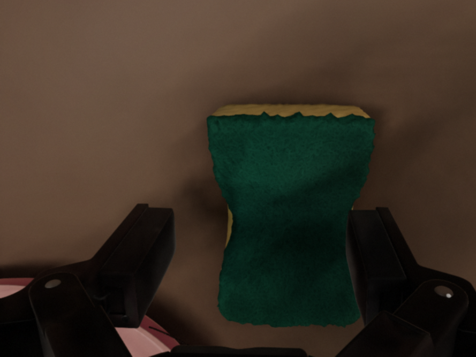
Quick sanity check: is point (34, 71) closer than 30 cm to the end effector tips? Write 1 for yes and 0 for no.
Answer:
1
Is moving up or moving down in the wrist cam view what aims the gripper at point (300, 241)? Tell me briefly.
Answer:
For the jaws to point directly at point (300, 241), the camera frame direction is down.
How far forward until the jaws are level with point (300, 241) (centimeters)? Tell me briefly.
Answer:
Only counting the approach direction, point (300, 241) is forward of the fingertip plane by 0.9 cm.
